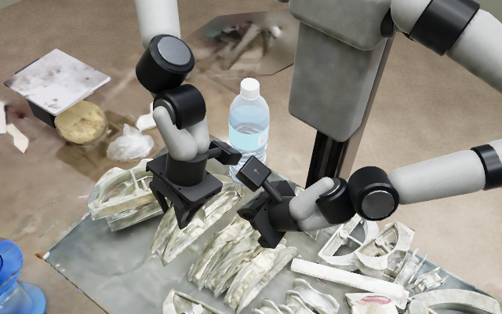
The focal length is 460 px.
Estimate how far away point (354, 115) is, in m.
1.014
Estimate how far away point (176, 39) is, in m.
0.604
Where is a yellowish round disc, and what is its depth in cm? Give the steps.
Position in the image: (82, 115)
Edge pixels: (62, 138), (104, 112)
Size in pixels = sqrt((104 - 62)**2 + (138 - 112)**2) = 49 px
Real size ~ 23.2 cm
Distance = focal length * real size / size in pixels = 460 * 23.2 / 49 = 217.8 cm
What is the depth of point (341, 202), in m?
0.674
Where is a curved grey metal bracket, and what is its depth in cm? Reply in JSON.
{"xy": [110, 207], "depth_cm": 84.6}
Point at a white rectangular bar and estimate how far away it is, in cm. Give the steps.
Position in the image: (329, 273)
Edge pixels: (291, 263), (403, 292)
Size in pixels = sqrt((403 - 291)**2 + (292 - 263)**2) = 116 px
Real size ~ 20.1 cm
Distance = focal length * real size / size in pixels = 460 * 20.1 / 116 = 79.7 cm
